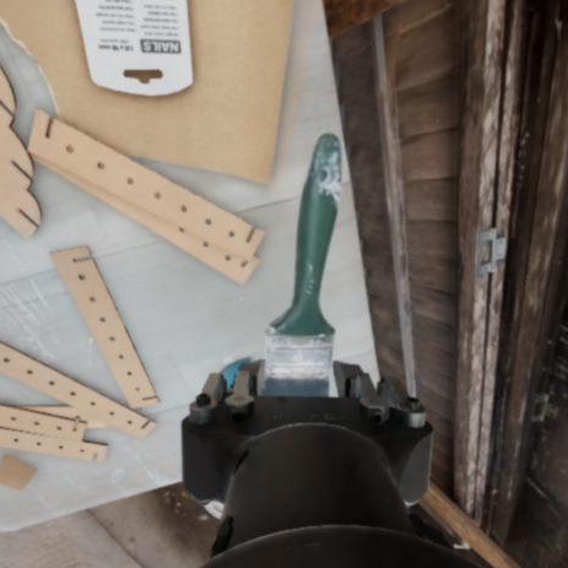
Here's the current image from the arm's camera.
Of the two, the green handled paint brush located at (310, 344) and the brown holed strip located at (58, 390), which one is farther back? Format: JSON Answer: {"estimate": "brown holed strip"}
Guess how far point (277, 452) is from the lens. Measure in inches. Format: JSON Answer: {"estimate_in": 3.0}
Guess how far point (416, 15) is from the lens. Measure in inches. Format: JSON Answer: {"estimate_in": 20.2}
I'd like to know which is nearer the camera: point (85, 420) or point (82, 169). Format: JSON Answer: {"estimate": "point (82, 169)"}
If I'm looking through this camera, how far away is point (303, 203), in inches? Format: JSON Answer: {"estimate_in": 7.2}
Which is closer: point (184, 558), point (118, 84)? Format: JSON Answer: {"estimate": "point (118, 84)"}
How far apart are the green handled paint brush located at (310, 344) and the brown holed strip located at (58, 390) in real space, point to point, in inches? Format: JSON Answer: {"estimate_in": 12.6}
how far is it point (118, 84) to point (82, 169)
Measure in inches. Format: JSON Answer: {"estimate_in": 2.9}
